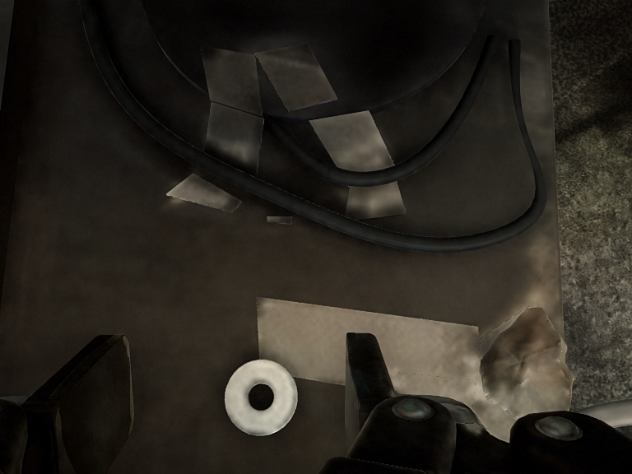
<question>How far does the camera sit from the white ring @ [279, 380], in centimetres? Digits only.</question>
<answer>16.5</answer>
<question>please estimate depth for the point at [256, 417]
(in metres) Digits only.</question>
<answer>0.163</answer>
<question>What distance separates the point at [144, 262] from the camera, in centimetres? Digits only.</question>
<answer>17.6</answer>
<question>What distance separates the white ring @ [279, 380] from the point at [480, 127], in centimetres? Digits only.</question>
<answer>9.3</answer>
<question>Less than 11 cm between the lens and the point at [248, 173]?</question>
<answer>No.</answer>
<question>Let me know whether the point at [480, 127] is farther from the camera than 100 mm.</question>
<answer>Yes.</answer>
